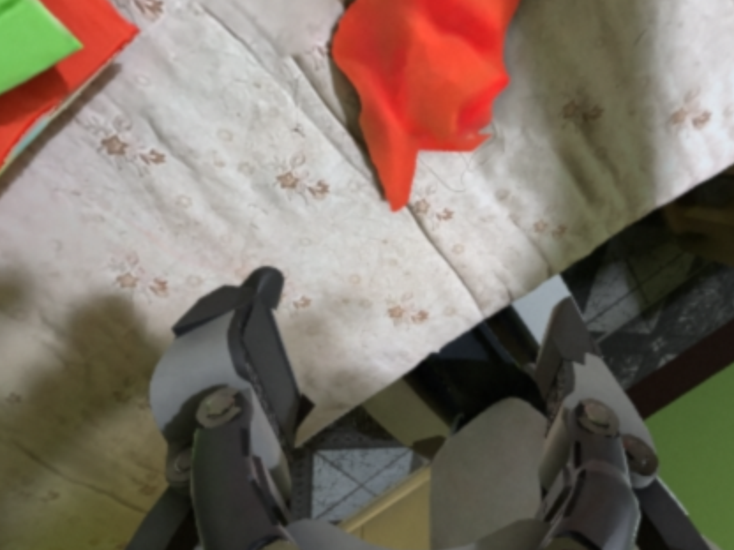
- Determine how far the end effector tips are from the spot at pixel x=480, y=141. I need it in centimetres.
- Close to 20.9 centimetres.
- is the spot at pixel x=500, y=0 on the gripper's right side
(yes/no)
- yes
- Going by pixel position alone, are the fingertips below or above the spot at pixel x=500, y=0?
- The fingertips appear below the spot at pixel x=500, y=0 in the photo.
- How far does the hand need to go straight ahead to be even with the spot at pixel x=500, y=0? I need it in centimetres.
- Approximately 20.7 centimetres.
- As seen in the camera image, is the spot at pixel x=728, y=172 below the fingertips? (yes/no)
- No.
